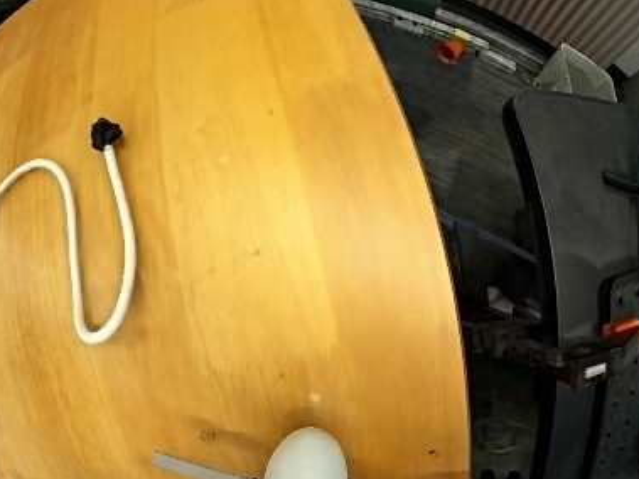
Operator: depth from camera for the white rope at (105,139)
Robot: It's 15.5 cm away.
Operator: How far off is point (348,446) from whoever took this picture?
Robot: It's 14.9 cm away.
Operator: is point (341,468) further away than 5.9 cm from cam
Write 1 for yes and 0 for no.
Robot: 1
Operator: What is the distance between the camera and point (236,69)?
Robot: Maybe 17.8 cm.
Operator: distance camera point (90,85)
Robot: Approximately 18.0 cm.
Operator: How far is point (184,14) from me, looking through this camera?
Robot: Around 18.7 cm.
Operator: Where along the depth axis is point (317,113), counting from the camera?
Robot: About 17.3 cm from the camera.
